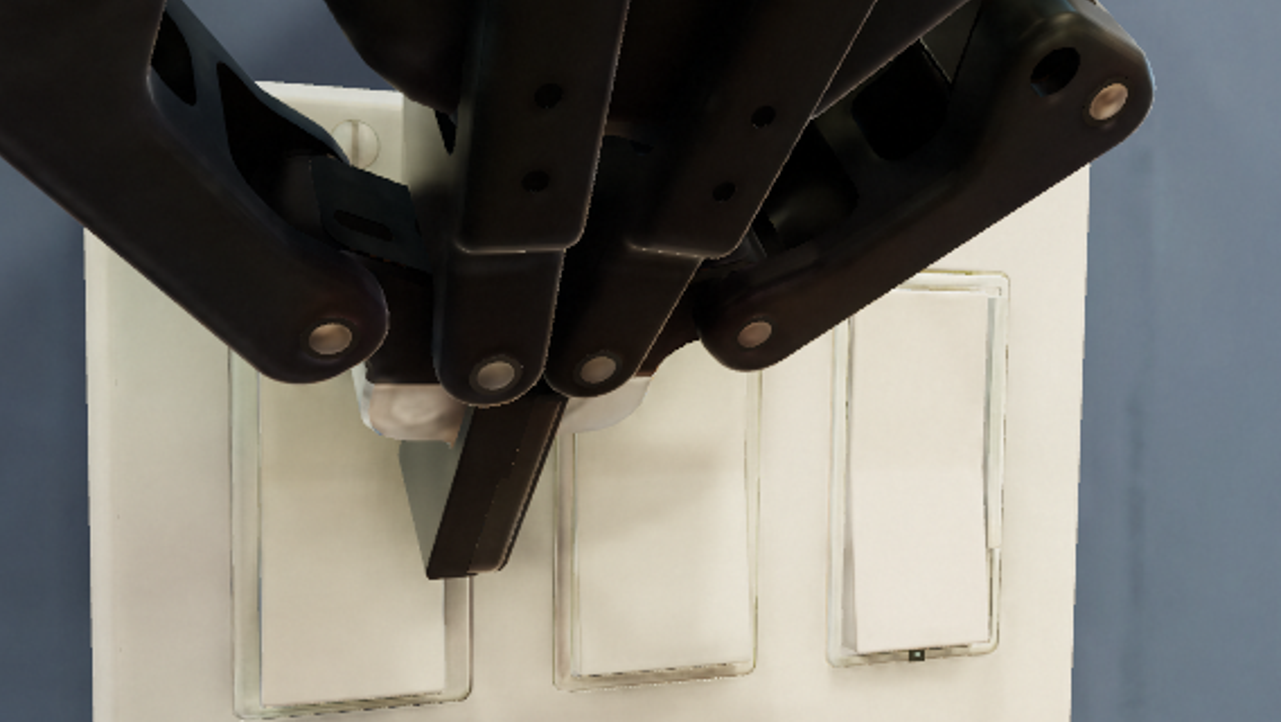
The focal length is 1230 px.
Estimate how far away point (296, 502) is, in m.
0.175
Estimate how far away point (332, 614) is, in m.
0.176
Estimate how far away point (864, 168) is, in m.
0.144
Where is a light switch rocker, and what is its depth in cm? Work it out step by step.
Location: (923, 465)
Edge pixels: (913, 291), (915, 649)
Apparent size = sqrt((915 - 913)^2 + (649 - 291)^2) = 358 px
Actual size: about 6.0 cm
Distance = focal length * actual size / apparent size = 1230 * 6.0 / 358 = 20.6 cm
